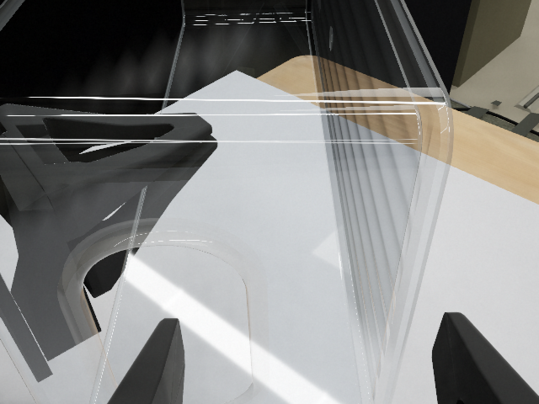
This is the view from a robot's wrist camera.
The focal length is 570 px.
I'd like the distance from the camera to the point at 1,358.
304 millimetres
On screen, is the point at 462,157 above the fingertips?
yes
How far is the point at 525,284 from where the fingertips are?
276 millimetres
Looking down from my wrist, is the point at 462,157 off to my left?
no
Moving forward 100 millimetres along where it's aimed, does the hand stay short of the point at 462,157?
yes
